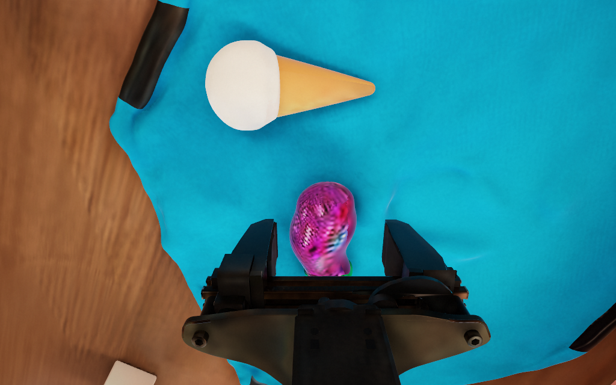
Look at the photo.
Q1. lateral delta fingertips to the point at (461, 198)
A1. right by 7.7 cm

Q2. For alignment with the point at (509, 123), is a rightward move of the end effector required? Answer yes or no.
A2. yes

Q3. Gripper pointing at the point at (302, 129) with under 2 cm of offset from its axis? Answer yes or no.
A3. no

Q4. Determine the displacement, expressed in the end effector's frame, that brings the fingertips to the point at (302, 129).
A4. left by 1.3 cm; up by 4.9 cm; forward by 2.7 cm

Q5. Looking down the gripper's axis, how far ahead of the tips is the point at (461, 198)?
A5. about 2.8 cm

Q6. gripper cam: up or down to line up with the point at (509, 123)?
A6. up

